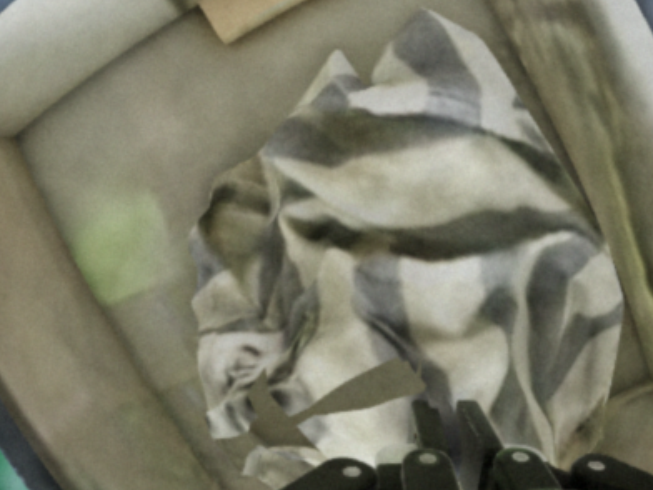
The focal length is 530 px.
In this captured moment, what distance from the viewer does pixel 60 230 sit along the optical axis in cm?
27.2

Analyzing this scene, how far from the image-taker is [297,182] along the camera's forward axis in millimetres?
203

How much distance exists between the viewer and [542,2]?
199 mm

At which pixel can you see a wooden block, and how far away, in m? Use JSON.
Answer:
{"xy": [252, 0], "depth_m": 0.238}

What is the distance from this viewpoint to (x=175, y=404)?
28.0cm

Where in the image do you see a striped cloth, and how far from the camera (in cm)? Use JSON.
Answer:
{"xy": [427, 169], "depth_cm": 17.6}

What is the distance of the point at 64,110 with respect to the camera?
0.26 metres

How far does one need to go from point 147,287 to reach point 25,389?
0.307 feet

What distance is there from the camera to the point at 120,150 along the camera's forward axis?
0.870ft

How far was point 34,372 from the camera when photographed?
202 millimetres

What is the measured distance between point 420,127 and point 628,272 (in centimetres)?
15.3

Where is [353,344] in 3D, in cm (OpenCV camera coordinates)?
(0.9, 3.1, 16.5)

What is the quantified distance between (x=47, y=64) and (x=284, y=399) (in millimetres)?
190

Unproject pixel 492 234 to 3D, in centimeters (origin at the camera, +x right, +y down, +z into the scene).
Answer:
(5.9, -0.5, 18.2)

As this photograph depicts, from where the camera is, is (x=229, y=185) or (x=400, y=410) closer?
(x=400, y=410)

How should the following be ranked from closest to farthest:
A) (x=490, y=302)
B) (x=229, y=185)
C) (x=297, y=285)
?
(x=490, y=302), (x=297, y=285), (x=229, y=185)

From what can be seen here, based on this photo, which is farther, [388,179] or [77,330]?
[77,330]

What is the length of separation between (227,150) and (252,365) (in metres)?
0.11

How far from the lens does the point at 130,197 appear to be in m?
0.27
